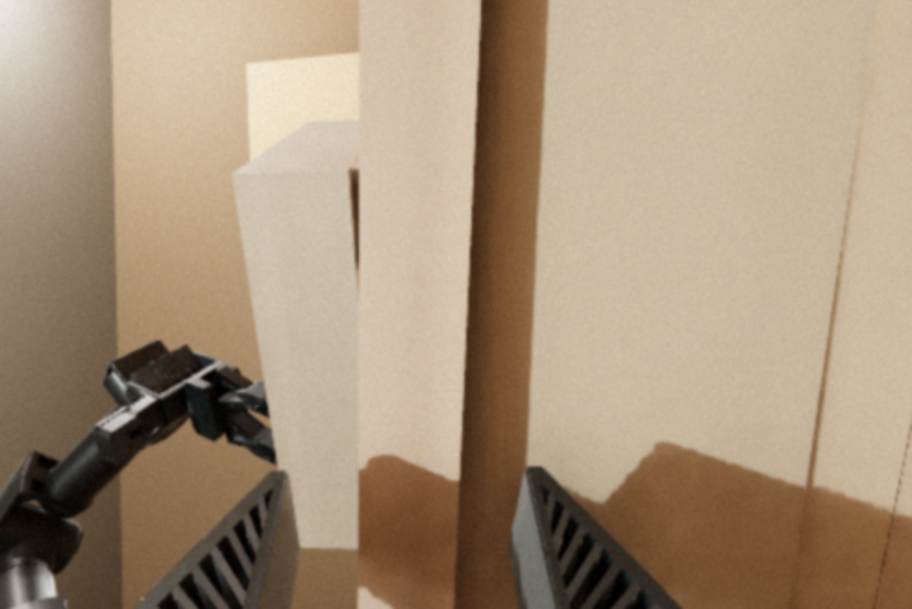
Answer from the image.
How far is the point at x=546, y=198 from my fingertips? I need it in centimetres. Roughly is fine.
approximately 7 cm

Where does the point at x=487, y=408 sit laterally compared with the fingertips? I need it in centimetres. Roughly is fine.
right by 2 cm

What's the fingertip-to-target distance if the target is the point at x=487, y=12? I need it in centimetres. Roughly is fine.
approximately 9 cm

